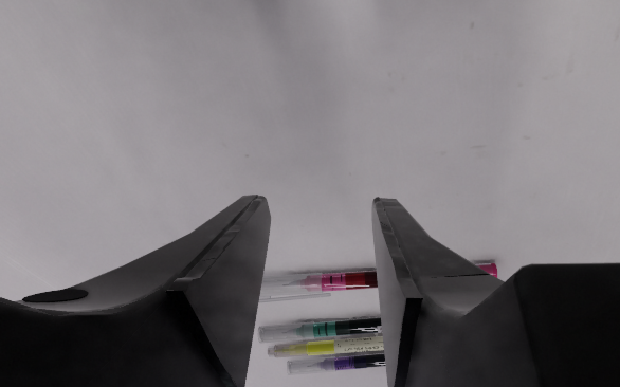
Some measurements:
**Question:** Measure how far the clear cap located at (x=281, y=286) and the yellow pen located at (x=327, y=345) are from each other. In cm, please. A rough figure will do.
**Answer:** Estimated: 11 centimeters.

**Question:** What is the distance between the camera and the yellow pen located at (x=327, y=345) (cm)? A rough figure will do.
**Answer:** I'd estimate 41 centimeters.

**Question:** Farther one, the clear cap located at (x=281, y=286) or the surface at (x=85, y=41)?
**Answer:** The clear cap located at (x=281, y=286) is deeper.

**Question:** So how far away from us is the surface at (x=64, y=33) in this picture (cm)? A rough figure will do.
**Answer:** Roughly 19 centimeters.

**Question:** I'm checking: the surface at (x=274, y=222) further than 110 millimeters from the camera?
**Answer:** yes

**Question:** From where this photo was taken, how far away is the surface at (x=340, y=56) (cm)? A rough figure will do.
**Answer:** Around 19 centimeters.

